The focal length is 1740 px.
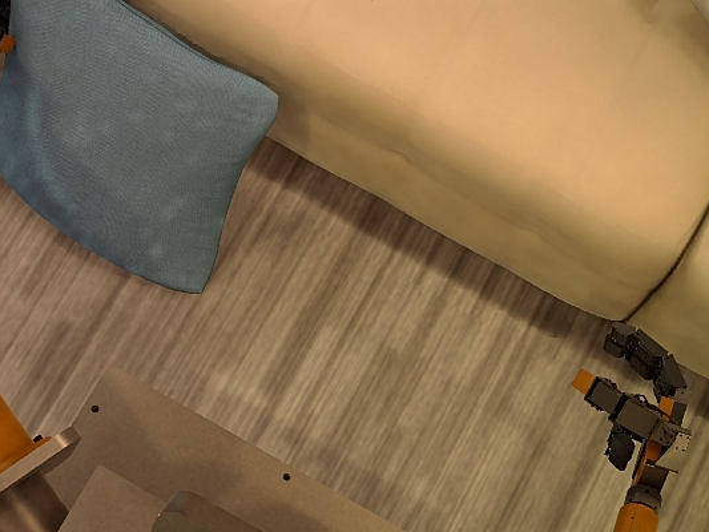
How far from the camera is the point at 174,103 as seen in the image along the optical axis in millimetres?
2421

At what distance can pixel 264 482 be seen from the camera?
2189 mm

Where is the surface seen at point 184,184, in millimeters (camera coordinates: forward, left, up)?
(2506, 245, 118)

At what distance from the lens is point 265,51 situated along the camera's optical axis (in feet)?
7.931

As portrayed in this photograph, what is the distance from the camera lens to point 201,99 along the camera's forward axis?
241.0cm

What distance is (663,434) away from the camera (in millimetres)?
2147

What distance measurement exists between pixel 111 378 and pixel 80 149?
1.406ft

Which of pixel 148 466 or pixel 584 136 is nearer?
pixel 148 466

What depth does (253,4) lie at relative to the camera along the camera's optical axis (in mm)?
2388

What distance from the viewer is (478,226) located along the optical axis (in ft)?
8.386

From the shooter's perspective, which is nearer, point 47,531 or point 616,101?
point 47,531

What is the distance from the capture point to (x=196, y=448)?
2190mm

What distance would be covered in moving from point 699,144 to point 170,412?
81.4 cm

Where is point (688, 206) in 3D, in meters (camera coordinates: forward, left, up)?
(2.378, -0.456, 0.081)

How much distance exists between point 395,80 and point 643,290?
1.561ft

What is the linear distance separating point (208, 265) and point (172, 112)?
0.307 metres

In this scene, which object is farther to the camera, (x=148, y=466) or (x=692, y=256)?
(x=692, y=256)
